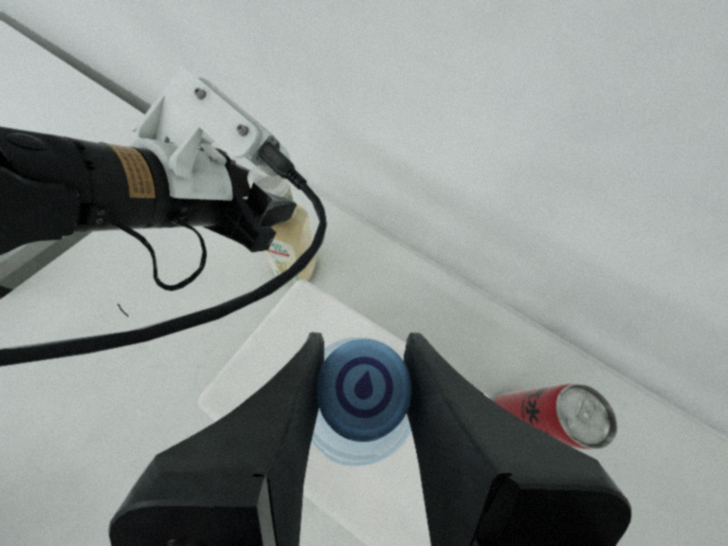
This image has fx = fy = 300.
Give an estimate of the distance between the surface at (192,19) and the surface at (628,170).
Around 21.4 in, point to point.
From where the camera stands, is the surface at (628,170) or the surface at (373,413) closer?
The surface at (373,413) is closer.
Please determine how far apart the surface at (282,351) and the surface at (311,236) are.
Just about 7.2 in.
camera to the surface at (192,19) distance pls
That's 16.0 in.
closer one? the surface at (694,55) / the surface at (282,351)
The nearer one is the surface at (694,55).
